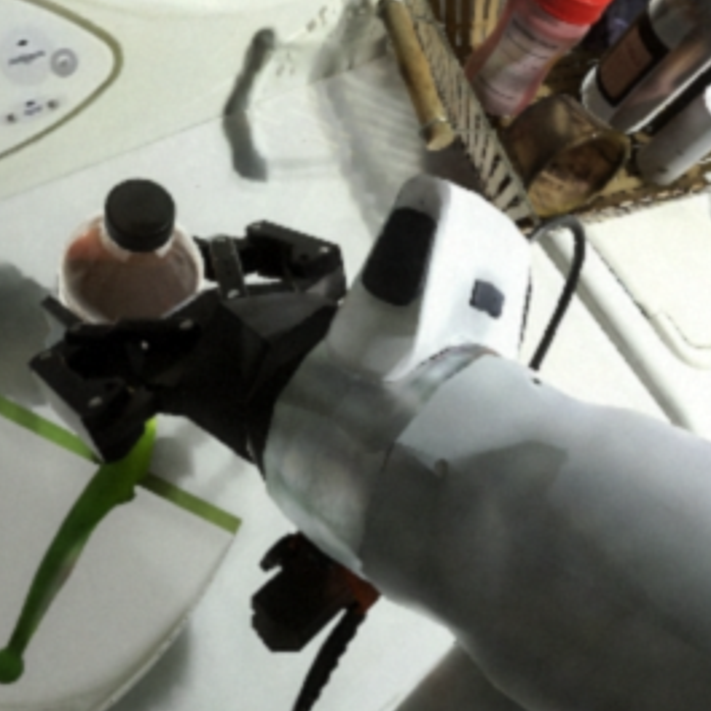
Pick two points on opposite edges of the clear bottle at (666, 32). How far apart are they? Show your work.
True span ≈ 6.8 cm
Endpoints: (642, 8), (704, 69)
Span in pixels = sqrt((704 - 642)^2 + (69 - 8)^2) = 87 px
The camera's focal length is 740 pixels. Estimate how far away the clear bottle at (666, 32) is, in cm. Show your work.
Depth = focal length * true span / span in pixels = 740 * 6.8 / 87 = 57.8 cm
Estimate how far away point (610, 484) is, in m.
0.174
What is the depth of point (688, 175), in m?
0.672
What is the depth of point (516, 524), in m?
0.179
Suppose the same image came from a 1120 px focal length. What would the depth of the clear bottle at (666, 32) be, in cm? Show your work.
Depth = focal length * true span / span in pixels = 1120 * 6.8 / 87 = 87.5 cm
